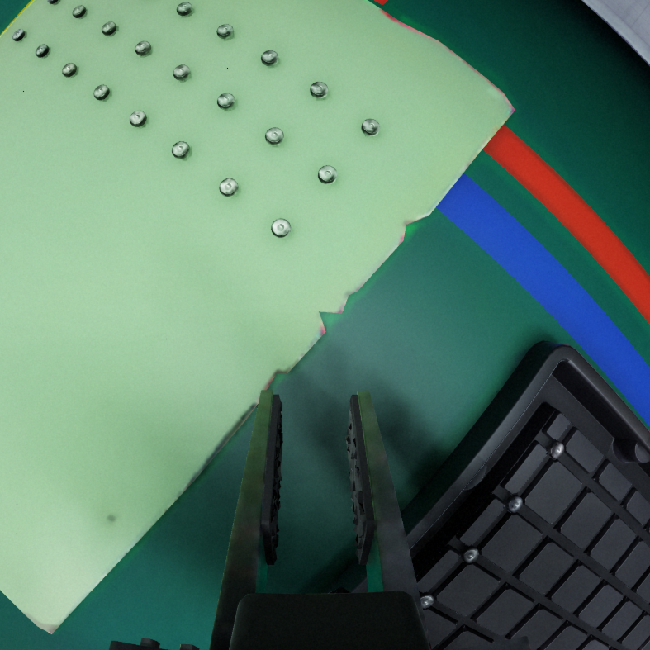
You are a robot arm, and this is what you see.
Prompt: how much deeper in the frame is the point at (276, 82) than the point at (272, 395)
(in mm)
Response: Approx. 51 mm.

Prompt: Would you say the point at (472, 585) lies more than 78 mm from where the camera is? True or false?
Response: True.

Prompt: What's the depth to the point at (562, 373) in mm?
Response: Approx. 191 mm.

